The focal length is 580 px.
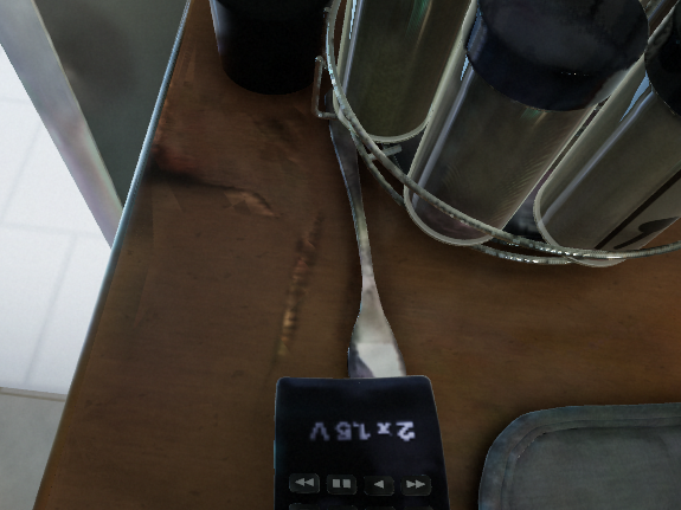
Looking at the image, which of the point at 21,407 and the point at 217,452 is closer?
the point at 217,452

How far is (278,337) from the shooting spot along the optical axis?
0.218 metres

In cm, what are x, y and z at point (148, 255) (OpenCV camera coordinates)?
(-7.7, 0.0, 22.9)

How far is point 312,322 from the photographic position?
0.728ft

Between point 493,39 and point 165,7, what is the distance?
0.286m

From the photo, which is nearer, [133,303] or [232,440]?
[232,440]

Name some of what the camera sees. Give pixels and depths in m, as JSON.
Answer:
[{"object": "fork", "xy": [370, 325], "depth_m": 0.217}]

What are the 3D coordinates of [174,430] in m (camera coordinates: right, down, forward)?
(-0.058, 0.061, 0.198)

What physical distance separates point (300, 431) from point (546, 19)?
0.120 m

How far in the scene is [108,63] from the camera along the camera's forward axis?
0.411 metres

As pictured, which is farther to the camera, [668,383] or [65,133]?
[65,133]

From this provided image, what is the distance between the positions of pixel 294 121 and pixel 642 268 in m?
0.164

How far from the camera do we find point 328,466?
0.142 meters

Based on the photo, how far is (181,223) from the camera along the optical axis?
23.8cm

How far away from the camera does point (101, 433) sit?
19.5 cm

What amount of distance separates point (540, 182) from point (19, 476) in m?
1.046

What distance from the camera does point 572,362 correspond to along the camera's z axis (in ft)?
0.736

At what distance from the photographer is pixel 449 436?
0.206 m
